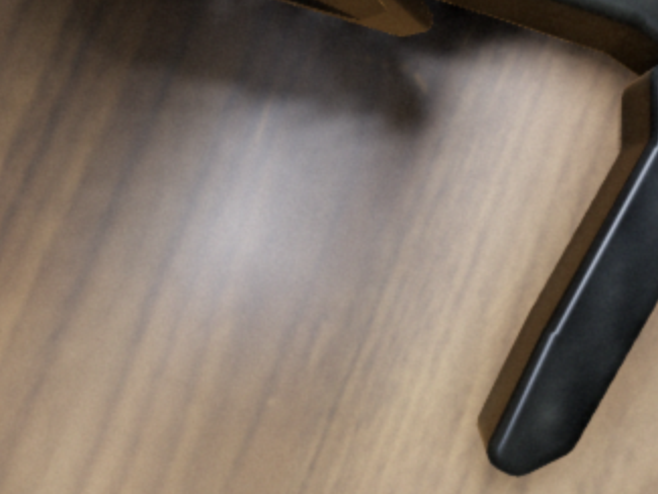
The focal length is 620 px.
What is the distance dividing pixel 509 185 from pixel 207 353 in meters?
0.07

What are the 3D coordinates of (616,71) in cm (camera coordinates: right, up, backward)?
(6.7, 4.1, -13.2)

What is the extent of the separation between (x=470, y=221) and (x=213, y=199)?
5.5 centimetres

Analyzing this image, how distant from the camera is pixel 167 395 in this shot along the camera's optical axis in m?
0.15

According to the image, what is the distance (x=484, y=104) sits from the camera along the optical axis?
136mm

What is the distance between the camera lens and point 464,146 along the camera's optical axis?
0.449 feet

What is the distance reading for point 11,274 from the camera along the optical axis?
15.0cm

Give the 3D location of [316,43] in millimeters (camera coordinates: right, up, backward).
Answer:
(-1, 45, -141)

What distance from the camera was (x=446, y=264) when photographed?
13.8 cm

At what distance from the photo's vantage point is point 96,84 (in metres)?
0.15

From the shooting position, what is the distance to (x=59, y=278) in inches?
5.86

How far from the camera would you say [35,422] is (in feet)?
0.49

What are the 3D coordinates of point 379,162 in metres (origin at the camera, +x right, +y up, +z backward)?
(0.012, 0.019, -0.140)

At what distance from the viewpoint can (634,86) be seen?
4.78 inches

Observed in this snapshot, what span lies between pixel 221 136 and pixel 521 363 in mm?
80
